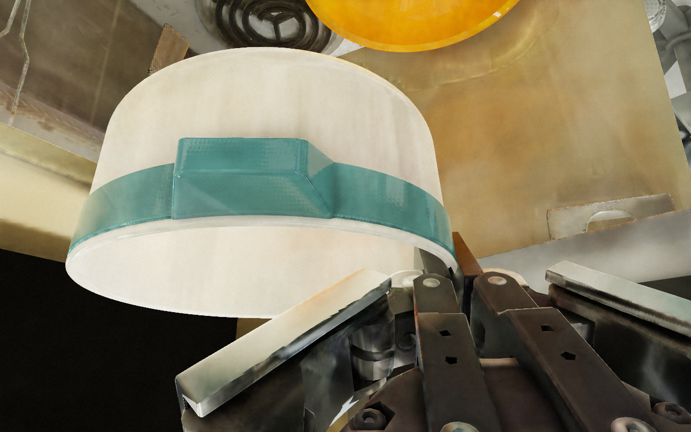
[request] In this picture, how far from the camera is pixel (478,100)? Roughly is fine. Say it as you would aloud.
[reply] Thirty-seven centimetres.
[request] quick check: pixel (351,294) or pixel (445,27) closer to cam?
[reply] Pixel (351,294).
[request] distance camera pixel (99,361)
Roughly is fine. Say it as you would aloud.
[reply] Thirty centimetres.
